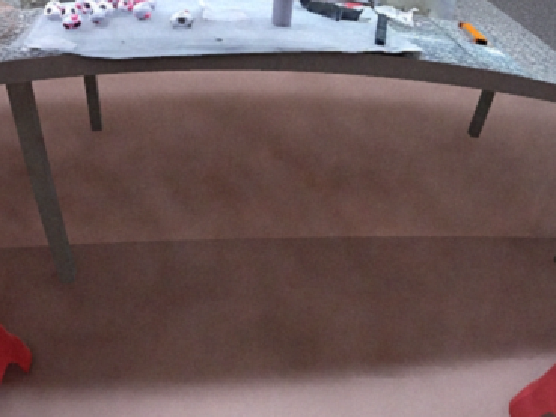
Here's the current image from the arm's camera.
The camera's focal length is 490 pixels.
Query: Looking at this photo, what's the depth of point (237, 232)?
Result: 4.5 feet
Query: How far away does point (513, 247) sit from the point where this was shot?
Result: 4.8 feet
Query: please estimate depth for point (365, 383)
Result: 3.4 feet
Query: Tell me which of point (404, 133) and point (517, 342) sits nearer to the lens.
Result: Point (517, 342)
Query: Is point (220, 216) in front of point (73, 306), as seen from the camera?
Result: No
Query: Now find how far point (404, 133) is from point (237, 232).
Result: 2.9 feet
